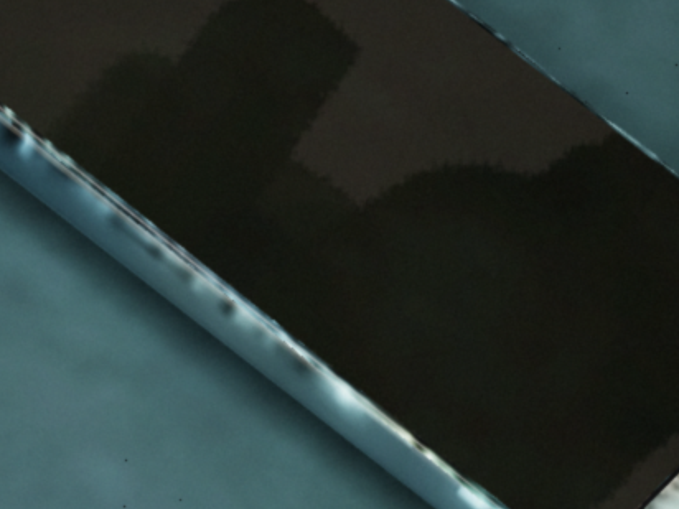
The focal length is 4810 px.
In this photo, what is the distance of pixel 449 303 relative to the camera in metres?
0.648

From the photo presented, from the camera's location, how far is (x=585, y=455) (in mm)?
639

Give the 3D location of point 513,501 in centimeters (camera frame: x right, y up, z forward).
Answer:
(2.3, -3.2, 63.0)

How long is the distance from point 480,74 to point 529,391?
0.056 m

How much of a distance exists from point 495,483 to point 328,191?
0.163ft

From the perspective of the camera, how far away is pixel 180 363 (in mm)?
636

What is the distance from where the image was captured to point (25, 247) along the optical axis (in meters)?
0.640

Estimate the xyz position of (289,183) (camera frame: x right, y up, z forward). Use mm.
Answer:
(-7, 10, 651)

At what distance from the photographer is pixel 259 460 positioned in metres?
0.630

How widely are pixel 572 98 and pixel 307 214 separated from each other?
0.052 meters

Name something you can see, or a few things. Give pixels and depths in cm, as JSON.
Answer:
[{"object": "black smartphone", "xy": [416, 168], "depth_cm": 66.2}]

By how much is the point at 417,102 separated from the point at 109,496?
8.4 cm

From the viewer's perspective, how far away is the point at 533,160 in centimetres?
67.0

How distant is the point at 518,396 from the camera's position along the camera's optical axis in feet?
2.105

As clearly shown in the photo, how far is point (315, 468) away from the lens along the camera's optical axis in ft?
2.076
